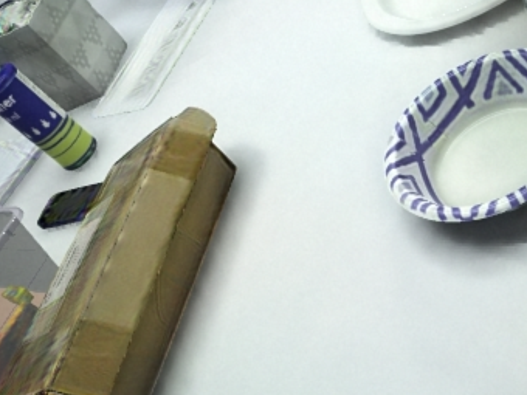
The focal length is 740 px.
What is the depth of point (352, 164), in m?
0.612
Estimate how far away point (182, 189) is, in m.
0.608
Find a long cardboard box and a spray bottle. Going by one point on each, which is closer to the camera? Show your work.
Long cardboard box: at (98, 360), depth ≈ 51.4 cm
Spray bottle: at (22, 99), depth ≈ 81.5 cm
Depths: 51.4 < 81.5
Closer: long cardboard box
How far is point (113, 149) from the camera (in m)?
0.863
